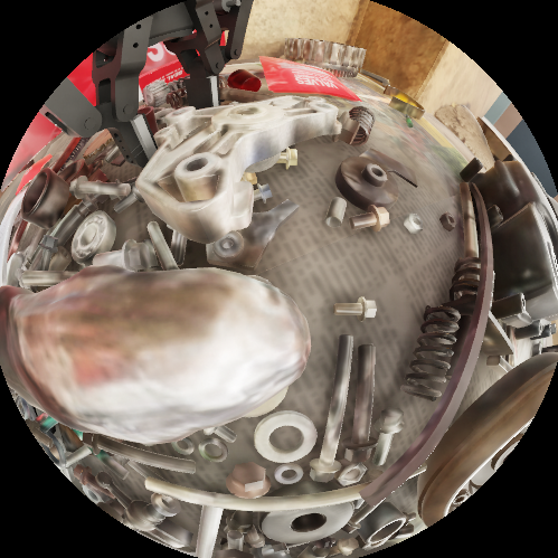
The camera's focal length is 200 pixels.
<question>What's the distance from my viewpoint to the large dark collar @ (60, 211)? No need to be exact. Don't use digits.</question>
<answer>seven centimetres</answer>
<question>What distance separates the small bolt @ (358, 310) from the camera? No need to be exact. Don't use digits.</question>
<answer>seven centimetres</answer>
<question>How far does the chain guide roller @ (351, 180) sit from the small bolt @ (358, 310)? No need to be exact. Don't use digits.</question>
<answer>six centimetres</answer>
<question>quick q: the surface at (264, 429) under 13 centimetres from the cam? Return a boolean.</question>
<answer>true</answer>
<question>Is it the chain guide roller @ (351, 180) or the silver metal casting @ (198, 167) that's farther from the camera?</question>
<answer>the chain guide roller</answer>
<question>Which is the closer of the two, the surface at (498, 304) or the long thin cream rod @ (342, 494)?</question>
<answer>the long thin cream rod @ (342, 494)</answer>
